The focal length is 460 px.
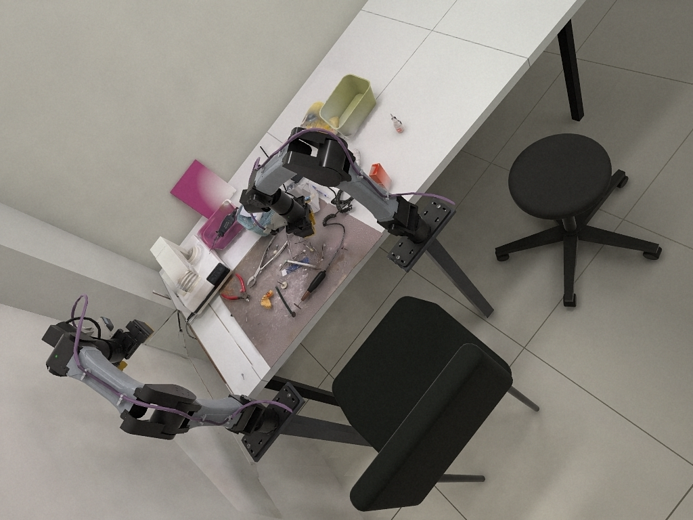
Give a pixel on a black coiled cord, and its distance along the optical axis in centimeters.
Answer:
(338, 204), 141.6 centimeters

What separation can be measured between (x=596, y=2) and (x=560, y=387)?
1.763 meters

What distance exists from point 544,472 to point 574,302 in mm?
585

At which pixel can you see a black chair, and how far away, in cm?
(426, 414), 84.0 cm

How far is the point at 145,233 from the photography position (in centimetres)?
167.2

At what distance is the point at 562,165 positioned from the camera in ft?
4.551

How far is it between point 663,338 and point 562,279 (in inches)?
14.49

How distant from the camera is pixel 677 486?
4.392 feet

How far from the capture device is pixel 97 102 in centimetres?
137.0

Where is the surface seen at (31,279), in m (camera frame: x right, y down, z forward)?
(-0.883, 0.054, 1.282)

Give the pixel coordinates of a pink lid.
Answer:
[212, 193]

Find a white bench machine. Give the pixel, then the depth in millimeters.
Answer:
[204,268], 1550 millimeters

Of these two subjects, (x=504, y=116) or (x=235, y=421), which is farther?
(x=504, y=116)

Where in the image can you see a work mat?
(360, 242)

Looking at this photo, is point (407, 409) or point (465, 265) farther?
point (465, 265)

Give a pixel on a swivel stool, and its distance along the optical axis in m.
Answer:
[563,193], 1.352 m

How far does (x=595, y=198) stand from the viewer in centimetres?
131.2

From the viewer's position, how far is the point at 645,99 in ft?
5.987

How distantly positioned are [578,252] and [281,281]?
1123 mm

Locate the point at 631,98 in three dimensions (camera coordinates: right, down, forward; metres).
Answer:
(1.154, -0.654, 1.856)

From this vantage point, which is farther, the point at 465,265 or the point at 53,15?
the point at 465,265

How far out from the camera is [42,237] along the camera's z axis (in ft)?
4.459

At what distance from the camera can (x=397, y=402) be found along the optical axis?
52.56 inches
